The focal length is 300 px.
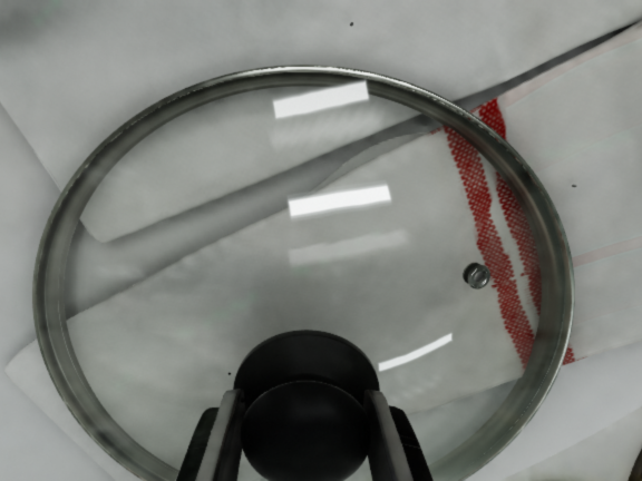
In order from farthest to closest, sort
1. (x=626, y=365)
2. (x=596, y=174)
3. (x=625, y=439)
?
1. (x=625, y=439)
2. (x=626, y=365)
3. (x=596, y=174)

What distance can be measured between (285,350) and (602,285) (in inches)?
5.95

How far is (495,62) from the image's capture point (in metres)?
0.118

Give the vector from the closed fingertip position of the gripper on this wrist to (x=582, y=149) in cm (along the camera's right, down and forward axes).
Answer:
(11.2, -10.2, 1.0)

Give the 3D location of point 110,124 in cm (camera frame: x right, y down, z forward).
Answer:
(-8.4, -4.6, 11.5)

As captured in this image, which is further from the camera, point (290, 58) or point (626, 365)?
point (626, 365)

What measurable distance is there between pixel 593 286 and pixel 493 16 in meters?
0.128

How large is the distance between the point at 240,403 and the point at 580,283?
0.532ft

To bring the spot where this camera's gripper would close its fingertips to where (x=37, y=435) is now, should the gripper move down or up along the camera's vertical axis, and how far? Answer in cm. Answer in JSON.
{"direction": "down", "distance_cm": 5.2}

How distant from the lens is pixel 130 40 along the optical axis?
0.348 feet

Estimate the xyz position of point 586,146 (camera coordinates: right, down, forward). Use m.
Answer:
(0.106, -0.038, 0.130)

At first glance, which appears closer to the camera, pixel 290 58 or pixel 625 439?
pixel 290 58

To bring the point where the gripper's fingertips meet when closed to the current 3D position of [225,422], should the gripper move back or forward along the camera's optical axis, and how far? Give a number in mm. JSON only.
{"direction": "back", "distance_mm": 24}

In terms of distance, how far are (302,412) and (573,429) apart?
19.7 cm

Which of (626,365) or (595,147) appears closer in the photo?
(595,147)

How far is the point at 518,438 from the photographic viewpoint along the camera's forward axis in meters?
0.195

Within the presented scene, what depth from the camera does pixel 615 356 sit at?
179 mm

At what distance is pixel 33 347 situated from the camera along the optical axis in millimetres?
144

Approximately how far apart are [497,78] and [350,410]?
13.1cm

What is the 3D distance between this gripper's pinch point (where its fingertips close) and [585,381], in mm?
169

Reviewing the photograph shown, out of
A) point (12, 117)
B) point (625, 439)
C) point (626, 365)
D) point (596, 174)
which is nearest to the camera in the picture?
point (12, 117)

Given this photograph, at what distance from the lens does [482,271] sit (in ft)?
0.393

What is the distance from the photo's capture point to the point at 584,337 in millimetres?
160

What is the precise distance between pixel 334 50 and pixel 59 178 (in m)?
0.123

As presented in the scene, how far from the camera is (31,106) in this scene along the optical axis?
0.111 meters

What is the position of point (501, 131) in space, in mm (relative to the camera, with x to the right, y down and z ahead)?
(70, -43, 126)

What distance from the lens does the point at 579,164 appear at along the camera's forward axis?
13.3cm
